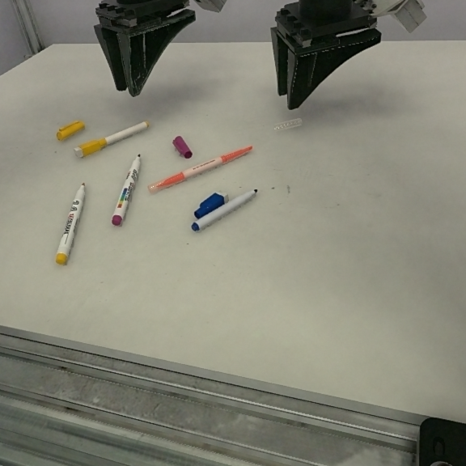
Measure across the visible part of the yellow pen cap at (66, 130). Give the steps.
Real size: about 4.2 cm
Edges: (56, 136), (82, 122)
Size in pixels = sqrt((82 - 56)^2 + (136 - 122)^2) = 30 px
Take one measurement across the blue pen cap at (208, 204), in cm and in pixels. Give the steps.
Real size: about 4.2 cm
Edges: (194, 213), (228, 193)
Size in pixels = sqrt((228 - 194)^2 + (213 - 193)^2) = 39 px
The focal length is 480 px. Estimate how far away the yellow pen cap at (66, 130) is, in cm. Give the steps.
Depth = focal length * real size / size in pixels = 480 * 4.2 / 30 = 67.2 cm
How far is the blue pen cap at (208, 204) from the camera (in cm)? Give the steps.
Depth = focal length * real size / size in pixels = 480 * 4.2 / 39 = 51.7 cm
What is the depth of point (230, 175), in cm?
54.5
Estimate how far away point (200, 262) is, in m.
0.435
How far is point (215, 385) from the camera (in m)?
0.340
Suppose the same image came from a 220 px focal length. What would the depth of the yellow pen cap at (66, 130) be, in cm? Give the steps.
Depth = focal length * real size / size in pixels = 220 * 4.2 / 30 = 30.8 cm
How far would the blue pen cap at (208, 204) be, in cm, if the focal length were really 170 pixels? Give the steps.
Depth = focal length * real size / size in pixels = 170 * 4.2 / 39 = 18.3 cm
